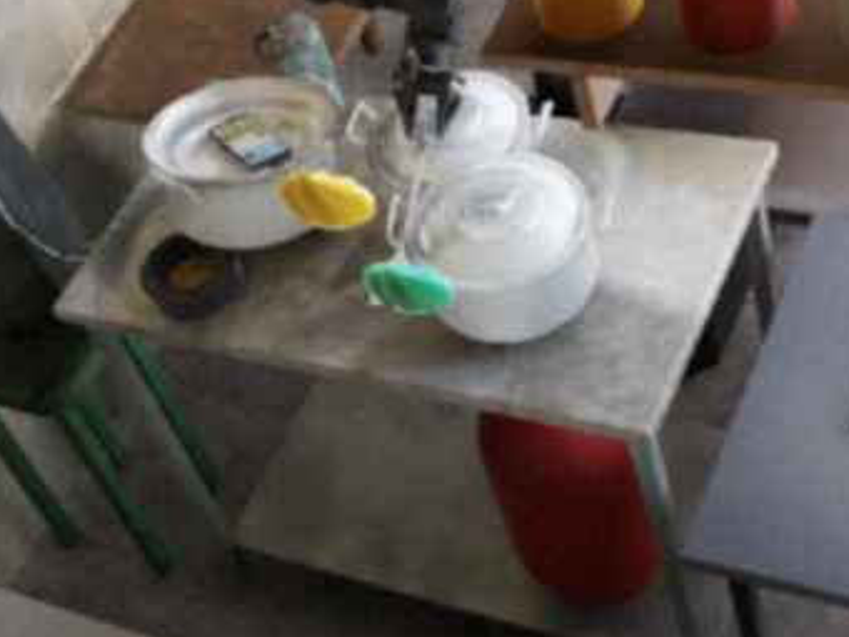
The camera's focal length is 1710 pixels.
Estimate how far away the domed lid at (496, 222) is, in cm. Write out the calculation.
Actual size ~ 27.1 cm
Edge pixels: (410, 252), (586, 193)
Apparent size = sqrt((586 - 410)**2 + (252 - 193)**2) = 186 px
Depth = focal length * actual size / apparent size = 1710 * 27.1 / 186 = 249.1 cm
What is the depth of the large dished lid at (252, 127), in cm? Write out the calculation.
Actual size ~ 33.7 cm
Edge pixels: (145, 154), (339, 106)
Apparent size = sqrt((339 - 145)**2 + (154 - 106)**2) = 200 px
Depth = focal length * actual size / apparent size = 1710 * 33.7 / 200 = 288.1 cm
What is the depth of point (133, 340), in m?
3.434
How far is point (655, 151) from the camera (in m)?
2.779
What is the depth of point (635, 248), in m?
2.652
